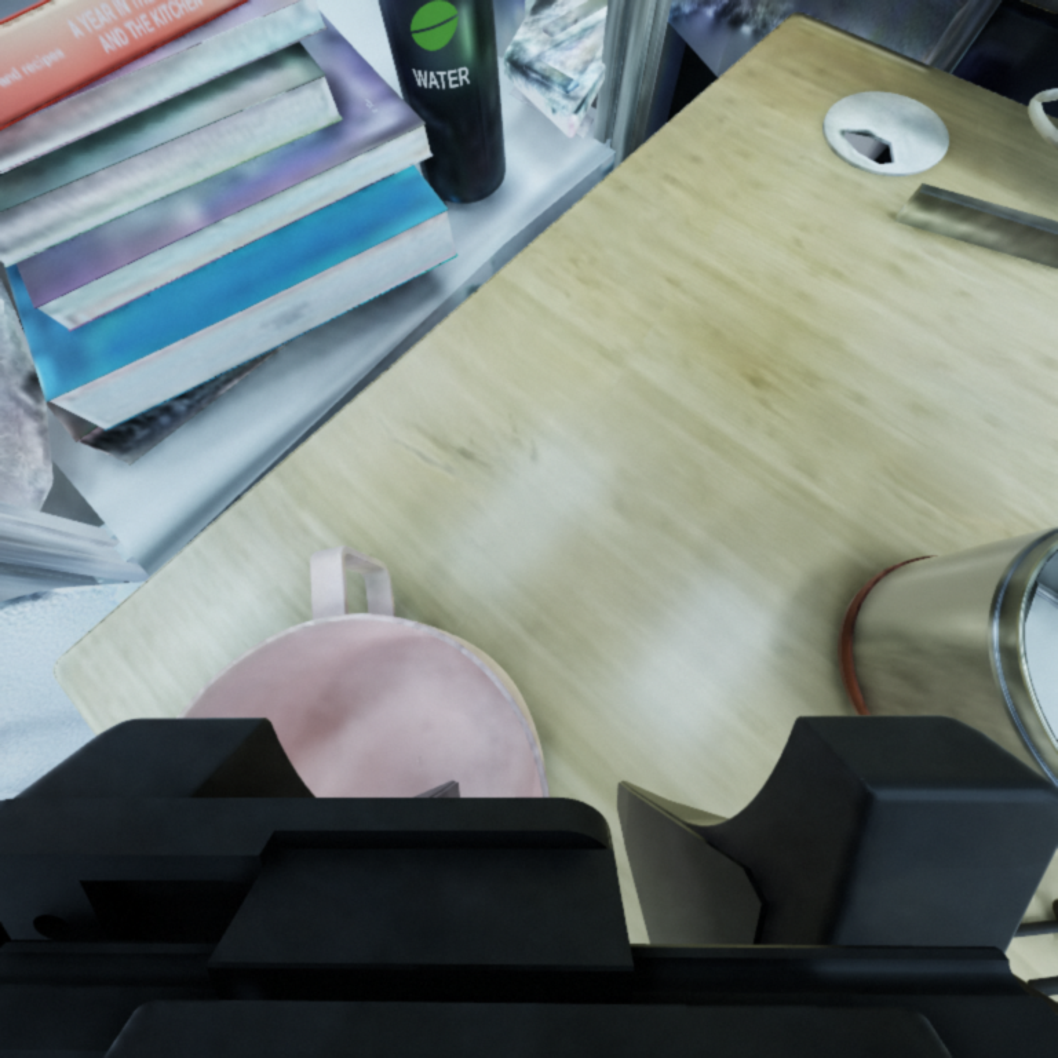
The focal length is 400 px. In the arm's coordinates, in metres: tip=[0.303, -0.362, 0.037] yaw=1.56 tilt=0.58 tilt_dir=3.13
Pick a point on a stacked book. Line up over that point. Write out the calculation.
Stacked book: at (244, 44)
Where the gripper would land: (538, 772)
Offset right in the image ≈ -0.169 m
Offset up in the image ≈ 0.394 m
Image right, in the arm's axes = (cos(yaw), sin(yaw)) = (cos(1.56), sin(1.56)) = (0.011, 1.000)
Image up, in the arm's axes = (-sin(yaw), cos(yaw)) = (-1.000, 0.011)
Move = offset right * image right + offset up * image up = -0.169 * (0.011, 1.000) + 0.394 * (-1.000, 0.011) = (-0.396, -0.165) m
Goal = tip + move = (0.303, -0.362) + (-0.396, -0.165) = (-0.093, -0.527) m
Distance to move = sqrt((-0.396)^2 + (-0.165)^2) = 0.429 m
Lined up already (within 0.02 m)? 0.429 >= 0.02, so no
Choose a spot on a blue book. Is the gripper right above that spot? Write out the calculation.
Blue book: at (94, 362)
Where the gripper would land: (538, 772)
Offset right in the image ≈ -0.271 m
Offset up in the image ≈ 0.218 m
Image right, in the arm's axes = (cos(yaw), sin(yaw)) = (cos(1.56), sin(1.56)) = (0.011, 1.000)
Image up, in the arm's axes = (-sin(yaw), cos(yaw)) = (-1.000, 0.011)
Move = offset right * image right + offset up * image up = -0.271 * (0.011, 1.000) + 0.218 * (-1.000, 0.011) = (-0.221, -0.269) m
Goal = tip + move = (0.303, -0.362) + (-0.221, -0.269) = (0.082, -0.631) m
Distance to move = sqrt((-0.221)^2 + (-0.269)^2) = 0.348 m
Lined up (within 0.02 m)? 0.348 >= 0.02, so no
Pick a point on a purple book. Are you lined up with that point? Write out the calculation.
Purple book: at (244, 194)
Where the gripper would land: (538, 772)
Offset right in the image ≈ -0.185 m
Offset up in the image ≈ 0.328 m
Image right, in the arm's axes = (cos(yaw), sin(yaw)) = (cos(1.56), sin(1.56)) = (0.011, 1.000)
Image up, in the arm's axes = (-sin(yaw), cos(yaw)) = (-1.000, 0.011)
Move = offset right * image right + offset up * image up = -0.185 * (0.011, 1.000) + 0.328 * (-1.000, 0.011) = (-0.330, -0.181) m
Goal = tip + move = (0.303, -0.362) + (-0.330, -0.181) = (-0.027, -0.543) m
Distance to move = sqrt((-0.330)^2 + (-0.181)^2) = 0.376 m
Lined up (within 0.02 m)? 0.376 >= 0.02, so no
